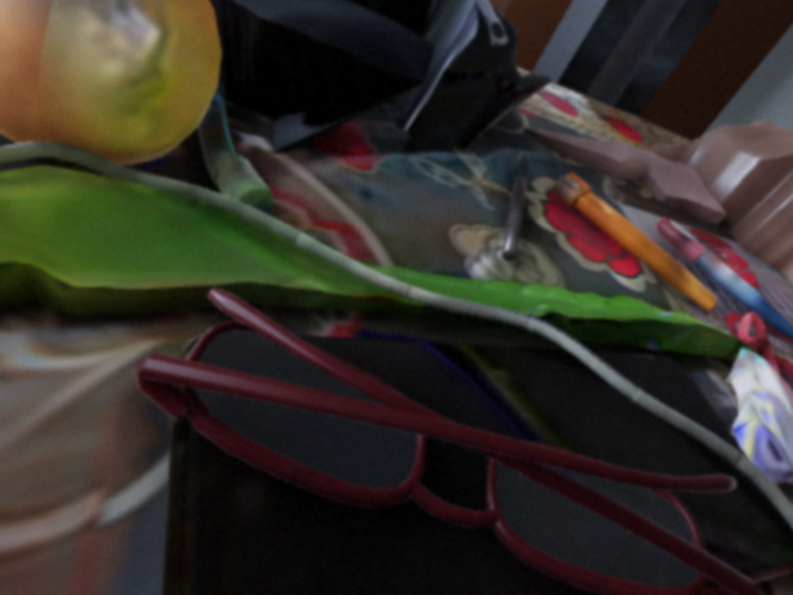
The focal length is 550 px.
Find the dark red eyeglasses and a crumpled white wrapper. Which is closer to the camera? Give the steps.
Dark red eyeglasses: at (602, 504), depth: about 10.8 cm
Crumpled white wrapper: at (781, 446), depth: about 18.8 cm
Depths: 10.8 < 18.8
Closer to the camera: dark red eyeglasses
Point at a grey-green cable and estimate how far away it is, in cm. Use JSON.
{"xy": [85, 157], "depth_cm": 14.7}
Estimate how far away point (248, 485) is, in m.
0.10
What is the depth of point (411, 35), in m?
0.25
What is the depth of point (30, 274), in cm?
11.7
